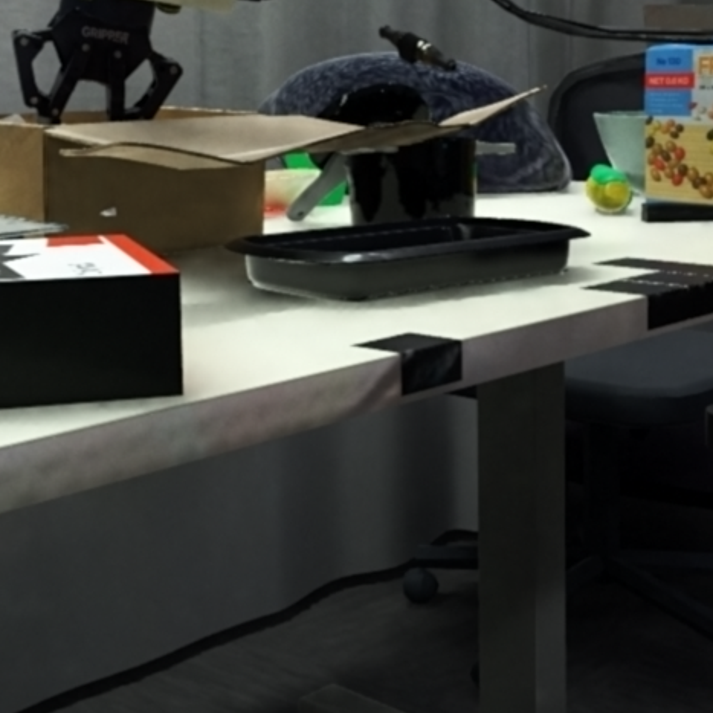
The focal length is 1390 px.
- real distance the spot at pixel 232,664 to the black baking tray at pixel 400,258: 149 cm
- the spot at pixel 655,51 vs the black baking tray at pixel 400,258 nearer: The black baking tray at pixel 400,258
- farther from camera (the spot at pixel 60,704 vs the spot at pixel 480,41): The spot at pixel 480,41
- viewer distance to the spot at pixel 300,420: 67 cm
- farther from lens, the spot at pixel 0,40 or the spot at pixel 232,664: The spot at pixel 232,664
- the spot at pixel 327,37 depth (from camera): 235 cm
